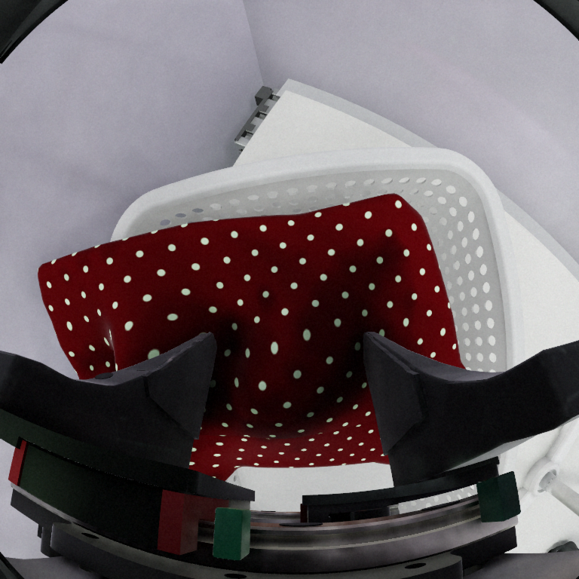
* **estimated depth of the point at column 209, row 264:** 6.0 inches
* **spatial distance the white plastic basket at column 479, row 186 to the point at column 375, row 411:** 6.1 inches
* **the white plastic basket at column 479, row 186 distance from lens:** 5.9 inches
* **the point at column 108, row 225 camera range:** 8.0 inches
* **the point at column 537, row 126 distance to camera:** 5.6 inches
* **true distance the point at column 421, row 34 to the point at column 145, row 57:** 8.0 inches
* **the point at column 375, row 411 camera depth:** 4.8 inches
